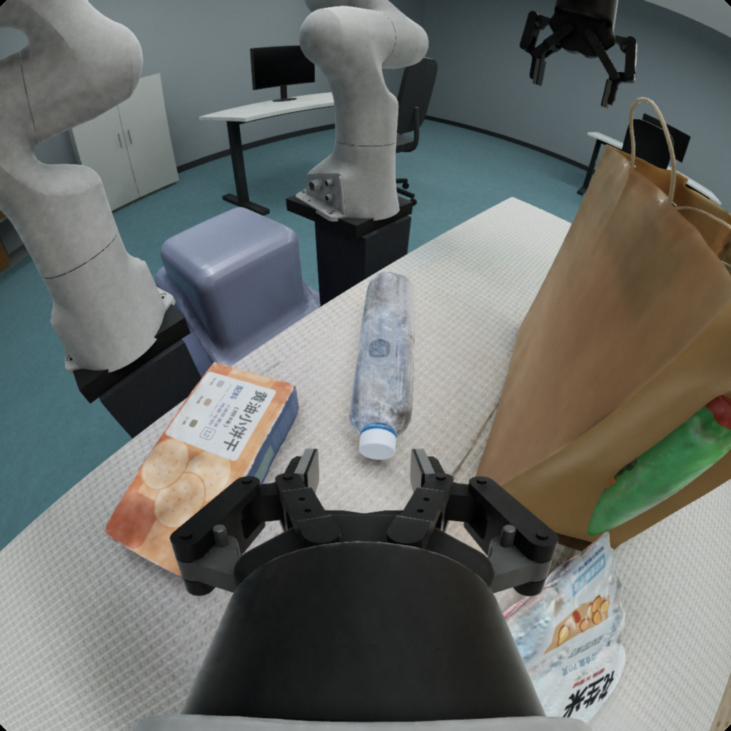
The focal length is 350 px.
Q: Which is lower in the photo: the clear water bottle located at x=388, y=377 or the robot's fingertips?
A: the robot's fingertips
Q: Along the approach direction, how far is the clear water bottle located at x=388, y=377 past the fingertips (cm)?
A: 12.9 cm
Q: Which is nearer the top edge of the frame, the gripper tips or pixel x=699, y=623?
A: the gripper tips
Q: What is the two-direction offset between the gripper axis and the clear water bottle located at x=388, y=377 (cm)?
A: right: 2.2 cm; up: 3.0 cm
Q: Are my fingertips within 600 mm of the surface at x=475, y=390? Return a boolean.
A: true
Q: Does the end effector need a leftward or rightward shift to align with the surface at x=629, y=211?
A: right
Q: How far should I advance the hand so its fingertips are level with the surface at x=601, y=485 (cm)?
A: 2.6 cm
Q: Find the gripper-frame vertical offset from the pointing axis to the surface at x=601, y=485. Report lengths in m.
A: down: 0.043 m
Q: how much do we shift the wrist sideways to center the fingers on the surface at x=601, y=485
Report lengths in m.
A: right: 0.190 m
